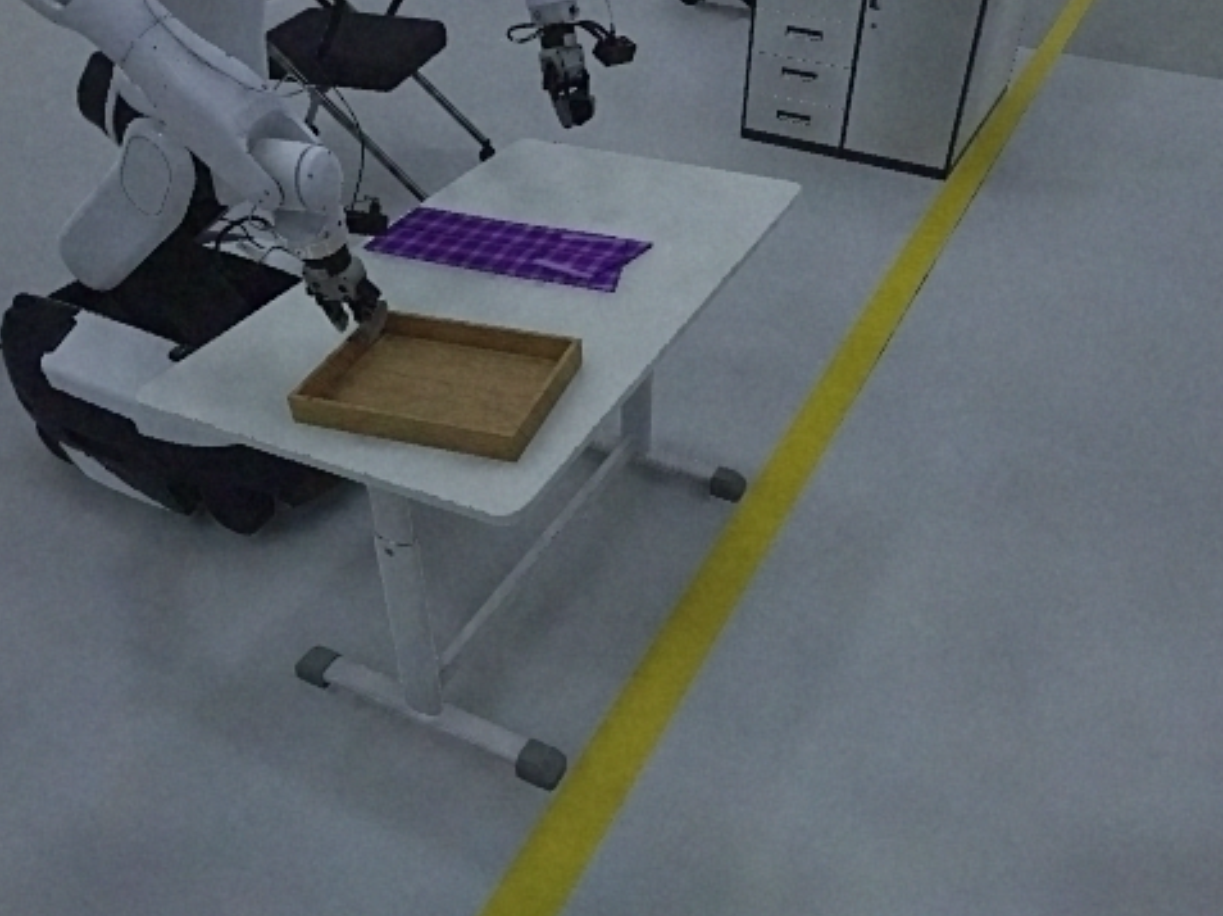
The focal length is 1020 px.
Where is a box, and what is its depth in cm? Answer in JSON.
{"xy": [398, 375], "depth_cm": 135.2}
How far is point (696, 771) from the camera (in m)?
1.640
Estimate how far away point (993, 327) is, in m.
2.745
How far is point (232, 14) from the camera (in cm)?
155.7
